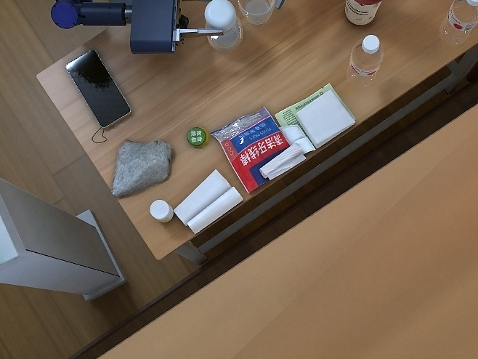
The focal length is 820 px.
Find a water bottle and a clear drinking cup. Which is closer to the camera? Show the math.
Water bottle: at (364, 68), depth ≈ 158.9 cm
Clear drinking cup: at (260, 7), depth ≈ 175.9 cm
Compare the depths: 158.9 < 175.9
Closer to the camera: water bottle
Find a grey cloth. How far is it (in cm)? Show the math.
Position in the image: (151, 163)
Endpoints: (116, 166), (168, 172)
Apparent size = sqrt((168 - 116)^2 + (172 - 166)^2) = 52 px
Physical size ≈ 10.9 cm
Depth = focal length * physical size / apparent size = 820 * 10.9 / 52 = 171.9 cm
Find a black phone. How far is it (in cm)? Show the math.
Position in the image: (90, 67)
Endpoints: (73, 60), (112, 125)
Apparent size = sqrt((112 - 73)^2 + (125 - 60)^2) = 76 px
Physical size ≈ 16.6 cm
Depth = focal length * physical size / apparent size = 820 * 16.6 / 76 = 179.1 cm
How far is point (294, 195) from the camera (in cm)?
245.7
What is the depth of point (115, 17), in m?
1.63
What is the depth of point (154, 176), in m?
1.70
